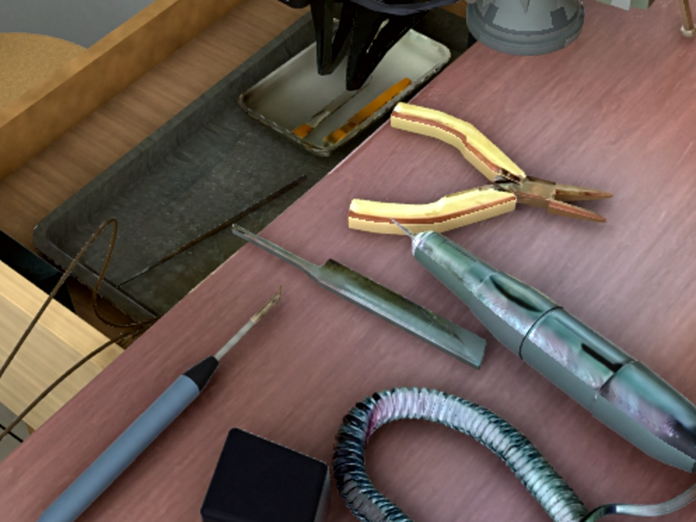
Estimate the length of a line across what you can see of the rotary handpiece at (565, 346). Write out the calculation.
Real size ≈ 2.8 cm
Edges: (544, 377), (583, 323)
Apparent size = √((583 - 544)² + (377 - 323)²) = 67 px
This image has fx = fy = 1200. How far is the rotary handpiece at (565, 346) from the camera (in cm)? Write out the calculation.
Depth = focal length · real size / apparent size = 1200 · 2.8 / 67 = 50.1 cm
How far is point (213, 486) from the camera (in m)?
0.471
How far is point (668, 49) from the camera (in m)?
0.667
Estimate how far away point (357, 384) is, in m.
0.534
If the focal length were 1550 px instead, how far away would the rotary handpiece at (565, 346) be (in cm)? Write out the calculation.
Depth = focal length · real size / apparent size = 1550 · 2.8 / 67 = 64.8 cm
